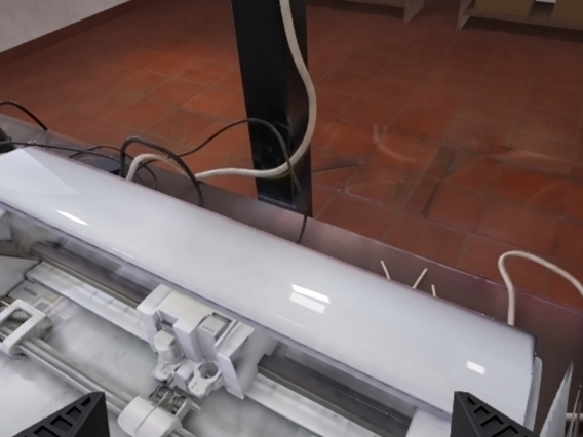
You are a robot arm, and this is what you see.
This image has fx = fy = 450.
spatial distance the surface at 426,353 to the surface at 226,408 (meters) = 0.187
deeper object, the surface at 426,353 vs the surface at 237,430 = surface at 237,430
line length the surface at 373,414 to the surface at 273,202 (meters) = 0.415
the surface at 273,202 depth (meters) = 0.721
